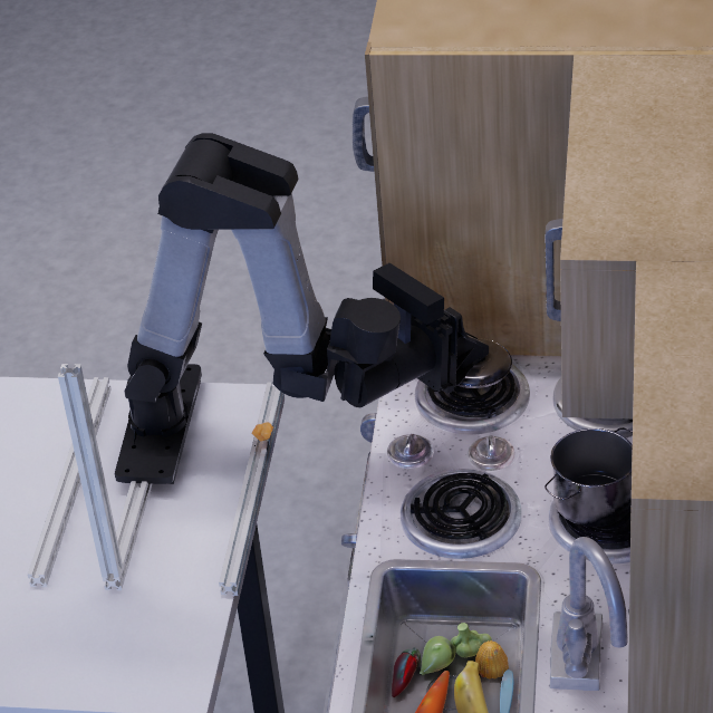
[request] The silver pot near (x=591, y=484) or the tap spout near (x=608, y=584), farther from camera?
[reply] The silver pot
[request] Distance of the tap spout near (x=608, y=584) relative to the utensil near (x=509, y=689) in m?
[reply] 0.27 metres
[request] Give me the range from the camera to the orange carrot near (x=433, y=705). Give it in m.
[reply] 2.16 metres
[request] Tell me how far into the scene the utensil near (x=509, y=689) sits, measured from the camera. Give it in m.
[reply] 2.19 metres
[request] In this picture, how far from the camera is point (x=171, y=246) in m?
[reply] 2.21 metres
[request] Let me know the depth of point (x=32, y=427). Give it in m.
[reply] 2.47 metres
